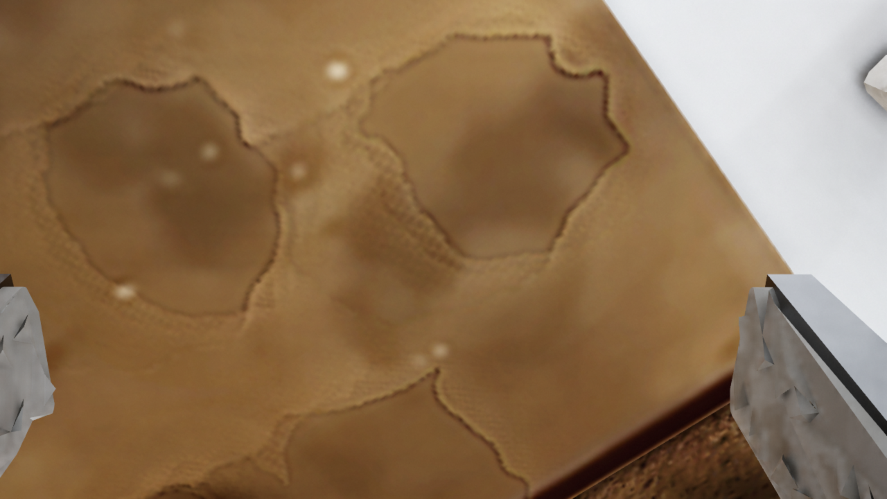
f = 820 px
How much does the wrist need to advance for the fingertips to be even with the spot at pixel (643, 477)? Give it in millimetres. Just the number.
62

In its own camera frame, must the tool tip rise or drop to point straight at the spot at pixel (643, 477)?
down

What about the spot at pixel (700, 219), within 190 mm of the jaw tips? Yes or no?
Yes

To get my fingers lined up with the spot at pixel (643, 477), which way and how far do I move sideways? Give it in millimetres. Just the number. Positive means right.
+47

Sideways adjustment for the spot at pixel (317, 304)? Give it in millimetres. Just the number. Positive means right.
-19

